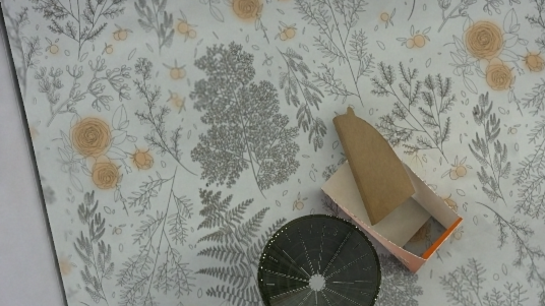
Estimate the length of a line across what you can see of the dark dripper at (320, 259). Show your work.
Real size ≈ 10.3 cm
Opposite edges: (259, 259), (379, 259)
Size in the image = 379 - 259 = 120 px
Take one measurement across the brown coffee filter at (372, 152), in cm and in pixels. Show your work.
Real size ≈ 9.4 cm
Opposite edges: (359, 117), (393, 209)
Size in the image = √((393 - 359)² + (209 - 117)²) = 98 px
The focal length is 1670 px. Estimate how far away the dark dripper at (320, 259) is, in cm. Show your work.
Depth = focal length × real size / size in the image = 1670 × 10.3 / 120 = 143.3 cm
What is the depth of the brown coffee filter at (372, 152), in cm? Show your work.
Depth = focal length × real size / size in the image = 1670 × 9.4 / 98 = 160.2 cm
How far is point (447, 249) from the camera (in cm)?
164.7
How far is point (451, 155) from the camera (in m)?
1.663
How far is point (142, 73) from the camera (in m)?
1.670
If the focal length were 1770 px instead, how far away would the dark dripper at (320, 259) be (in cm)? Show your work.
Depth = focal length × real size / size in the image = 1770 × 10.3 / 120 = 151.9 cm
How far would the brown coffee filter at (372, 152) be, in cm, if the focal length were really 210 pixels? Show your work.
Depth = focal length × real size / size in the image = 210 × 9.4 / 98 = 20.1 cm
